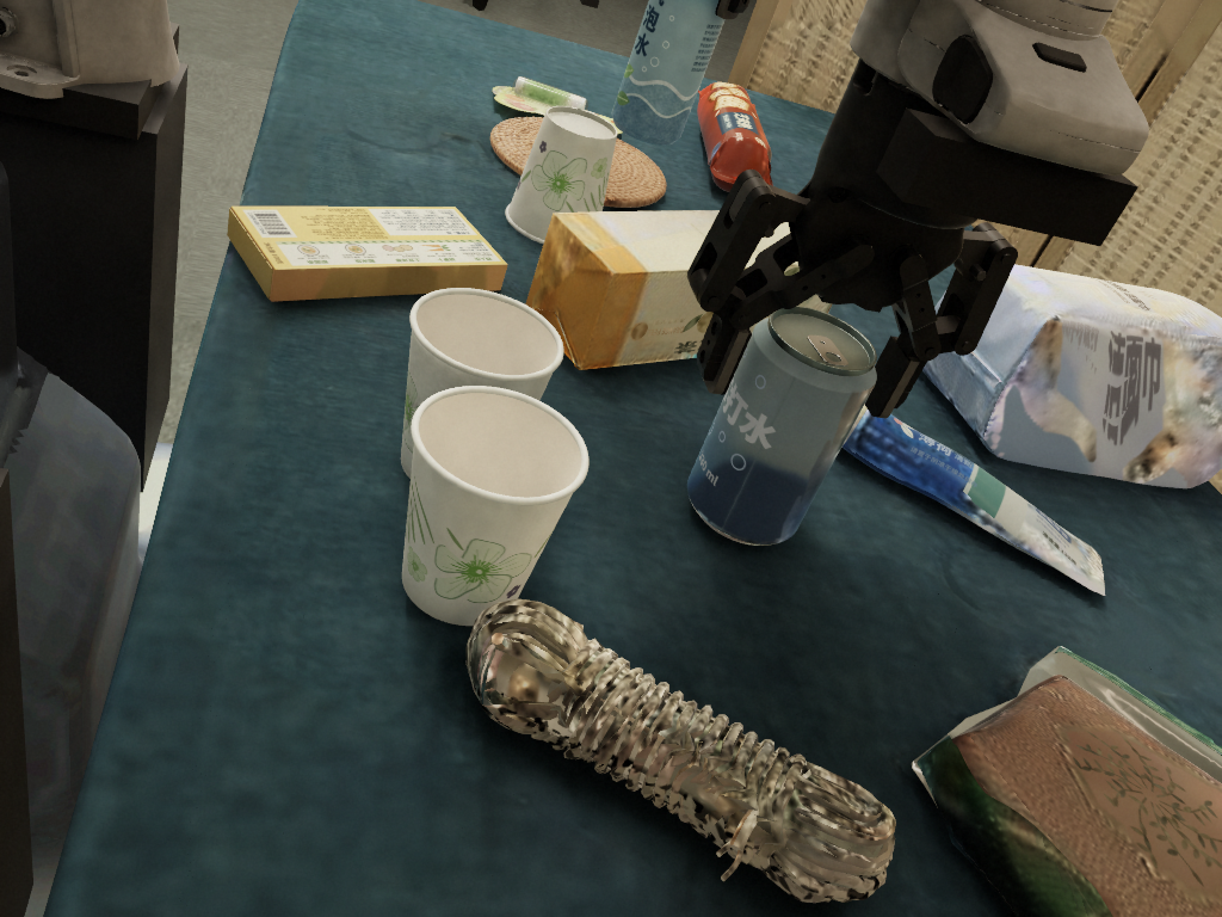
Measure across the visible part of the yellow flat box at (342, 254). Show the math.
True span ≈ 15.9 cm
Edge pixels: (238, 254), (497, 254)
Apparent span = 497 - 238 = 259 px
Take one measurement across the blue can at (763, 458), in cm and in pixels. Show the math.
True span ≈ 12.6 cm
Edge pixels: (724, 537), (834, 316)
Apparent span = sqrt((834 - 724)^2 + (537 - 316)^2) = 247 px
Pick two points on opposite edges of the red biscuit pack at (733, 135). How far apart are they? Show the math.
True span ≈ 5.5 cm
Edge pixels: (704, 142), (762, 130)
Apparent span = sqrt((762 - 704)^2 + (142 - 130)^2) = 59 px
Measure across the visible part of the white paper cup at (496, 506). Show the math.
True span ≈ 6.3 cm
Edge pixels: (408, 501), (563, 511)
Apparent span = sqrt((563 - 408)^2 + (511 - 501)^2) = 155 px
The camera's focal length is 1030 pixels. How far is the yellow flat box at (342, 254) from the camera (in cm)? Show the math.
Depth = focal length * true span / apparent span = 1030 * 15.9 / 259 = 63.2 cm
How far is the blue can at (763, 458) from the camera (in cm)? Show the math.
Depth = focal length * true span / apparent span = 1030 * 12.6 / 247 = 52.5 cm
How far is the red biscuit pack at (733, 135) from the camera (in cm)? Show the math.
Depth = focal length * true span / apparent span = 1030 * 5.5 / 59 = 96.0 cm
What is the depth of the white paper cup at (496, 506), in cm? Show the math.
Depth = focal length * true span / apparent span = 1030 * 6.3 / 155 = 41.9 cm
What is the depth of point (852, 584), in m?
0.545
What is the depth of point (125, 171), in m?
0.722
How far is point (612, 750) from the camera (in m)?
0.380
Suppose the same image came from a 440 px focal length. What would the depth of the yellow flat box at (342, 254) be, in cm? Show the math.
Depth = focal length * true span / apparent span = 440 * 15.9 / 259 = 27.0 cm
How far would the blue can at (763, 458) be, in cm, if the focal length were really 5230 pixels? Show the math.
Depth = focal length * true span / apparent span = 5230 * 12.6 / 247 = 266.8 cm
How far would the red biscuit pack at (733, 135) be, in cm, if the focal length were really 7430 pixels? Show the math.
Depth = focal length * true span / apparent span = 7430 * 5.5 / 59 = 692.6 cm
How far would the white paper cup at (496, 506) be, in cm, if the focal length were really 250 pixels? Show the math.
Depth = focal length * true span / apparent span = 250 * 6.3 / 155 = 10.2 cm
